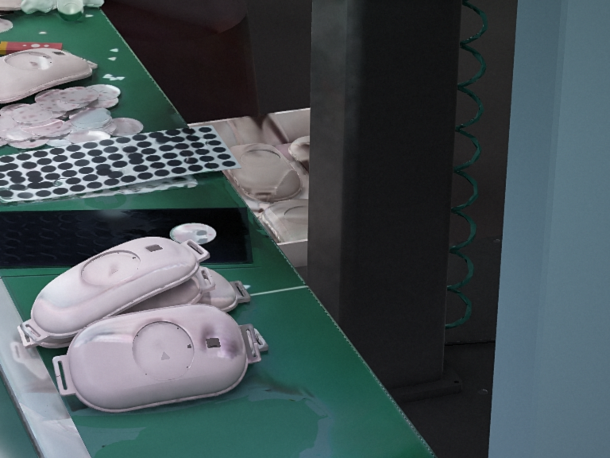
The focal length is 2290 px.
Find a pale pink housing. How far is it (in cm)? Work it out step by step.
Position in the image: (100, 373)
Endpoints: (148, 310), (164, 404)
Apparent size = sqrt((164 - 148)**2 + (404 - 310)**2) = 95 px
Physical size ~ 9.4 cm
Distance = focal length * physical size / apparent size = 2290 * 9.4 / 95 = 226.6 cm
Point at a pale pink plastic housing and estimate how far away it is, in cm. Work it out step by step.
Position in the image: (94, 298)
Endpoints: (20, 327), (194, 241)
Apparent size = sqrt((194 - 20)**2 + (327 - 241)**2) = 194 px
Physical size ~ 20.1 cm
Distance = focal length * physical size / apparent size = 2290 * 20.1 / 194 = 237.3 cm
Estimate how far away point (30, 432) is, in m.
2.16
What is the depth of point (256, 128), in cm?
348.8
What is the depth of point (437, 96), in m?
2.65
